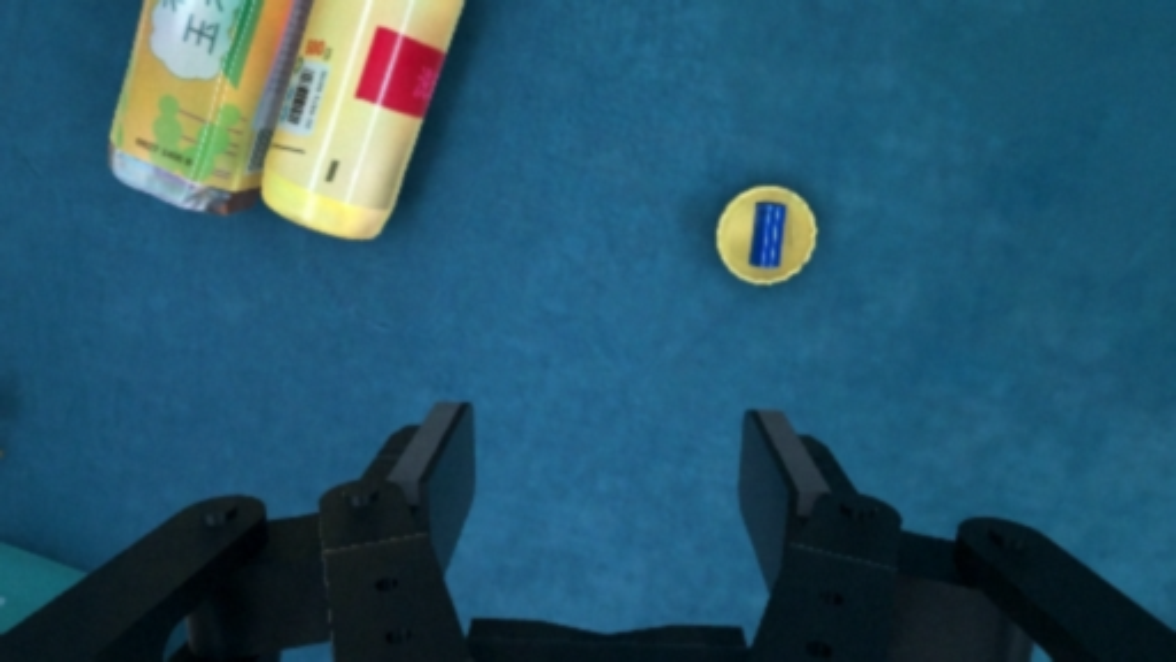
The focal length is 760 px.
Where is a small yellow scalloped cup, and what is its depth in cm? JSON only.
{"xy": [802, 224], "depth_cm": 37.0}
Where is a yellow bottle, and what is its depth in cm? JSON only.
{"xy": [361, 157], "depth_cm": 32.9}
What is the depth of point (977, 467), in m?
0.412
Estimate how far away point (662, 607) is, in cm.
44.5
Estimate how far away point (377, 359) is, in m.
0.410
